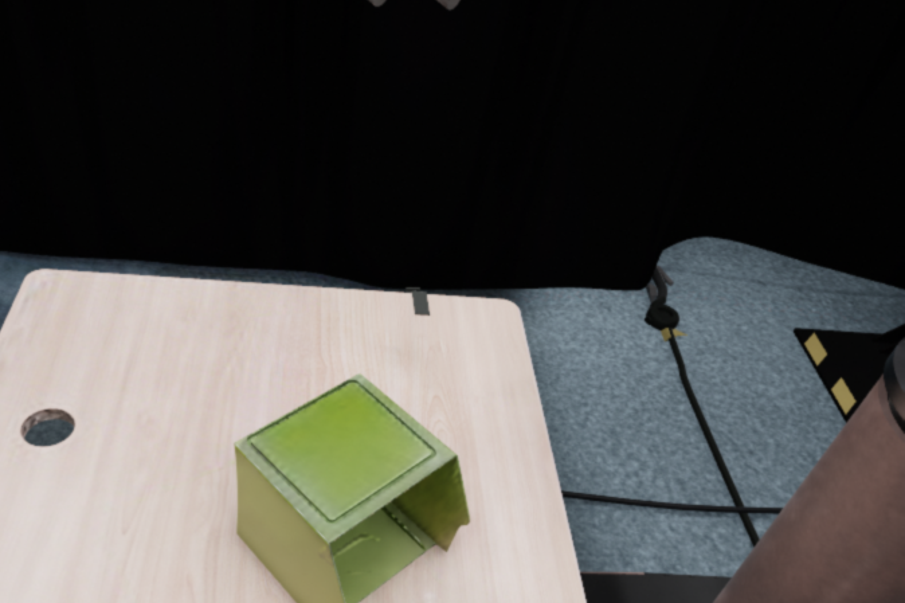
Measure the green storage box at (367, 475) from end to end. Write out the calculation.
Real span ≈ 18.6 cm
Endpoints: (260, 559), (427, 429)
Span in pixels = sqrt((427 - 260)^2 + (559 - 429)^2) = 212 px
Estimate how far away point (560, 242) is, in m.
2.027
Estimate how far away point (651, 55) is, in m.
1.725
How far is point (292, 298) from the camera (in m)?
1.003
